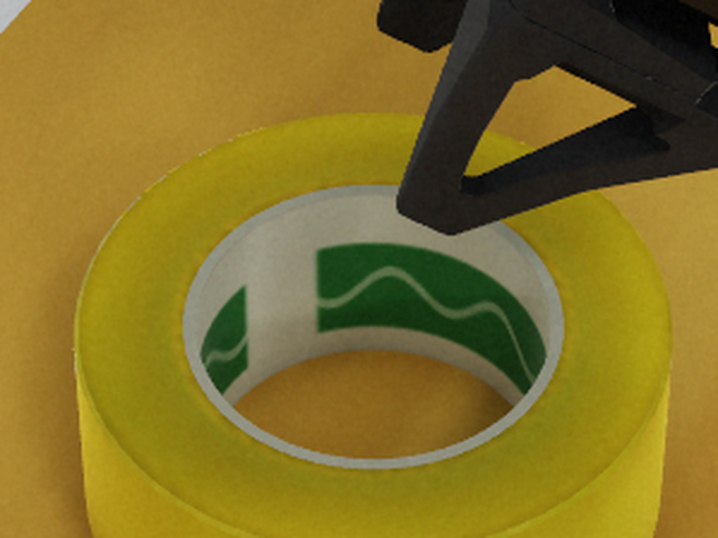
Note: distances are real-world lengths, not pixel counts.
Prompt: How long would a straight line from the point at x=159, y=510 to the point at x=438, y=500 be?
Response: 5.9 cm

Prompt: camera to the point at x=491, y=246 distance pls
Response: 91.3 cm

Prompt: In this picture, how far from the camera is the point at x=159, y=510?
Response: 86.3 cm

Prompt: Depth to the point at x=438, y=500, please.
Response: 85.6 cm

